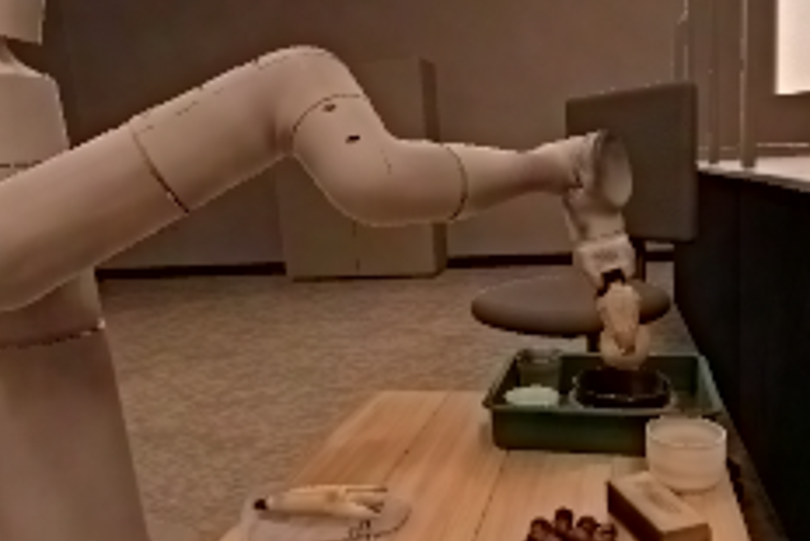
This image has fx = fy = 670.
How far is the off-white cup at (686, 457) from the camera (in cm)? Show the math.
Physical size ≈ 9.5 cm
Opposite edges: (645, 457), (726, 457)
Apparent size = 726 − 645 = 81 px
Distance = focal length × physical size ÷ apparent size = 670 × 9.5 ÷ 81 = 78.6 cm
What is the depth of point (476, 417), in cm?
112.4
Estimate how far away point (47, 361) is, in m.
0.84
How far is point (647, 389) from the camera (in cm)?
106.8
